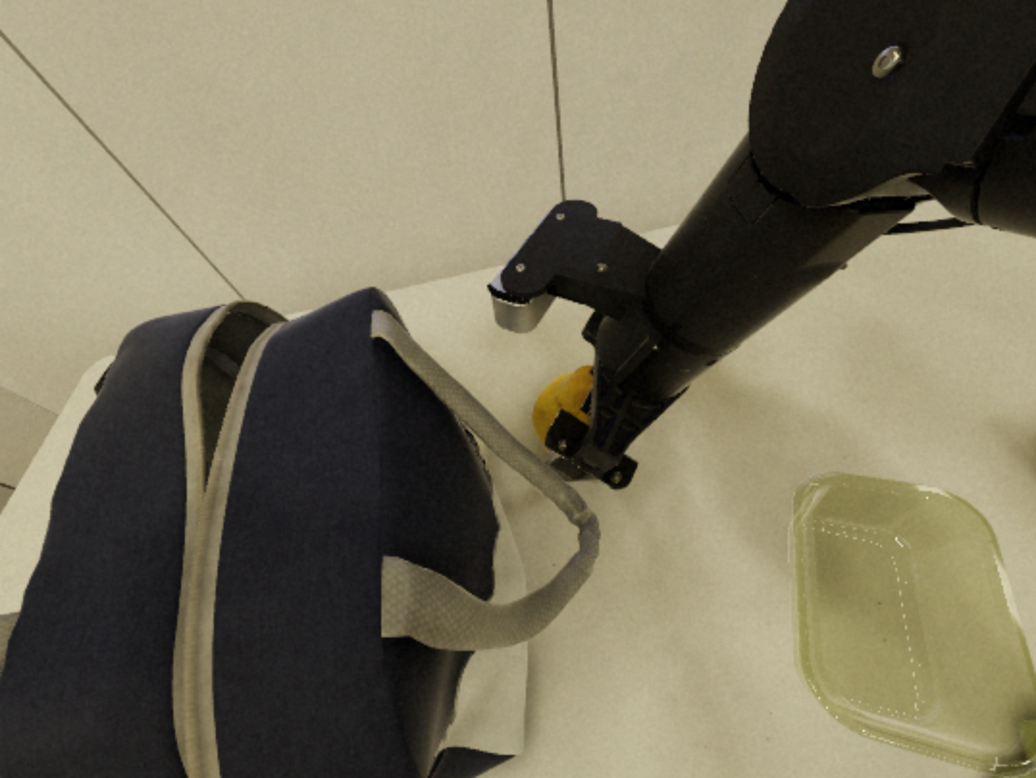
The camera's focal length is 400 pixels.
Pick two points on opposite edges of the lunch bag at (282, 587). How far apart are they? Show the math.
Actual size ≈ 22.9 cm
Edges: (57, 483), (525, 699)
Size in pixels = sqrt((525 - 57)^2 + (699 - 483)^2) = 515 px
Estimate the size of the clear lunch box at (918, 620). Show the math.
Actual size ≈ 13.9 cm
Edges: (913, 483), (923, 754)
Size in pixels = sqrt((923 - 913)^2 + (754 - 483)^2) = 271 px
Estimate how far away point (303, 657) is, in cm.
10.8
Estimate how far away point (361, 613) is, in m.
0.109
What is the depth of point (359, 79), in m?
0.350
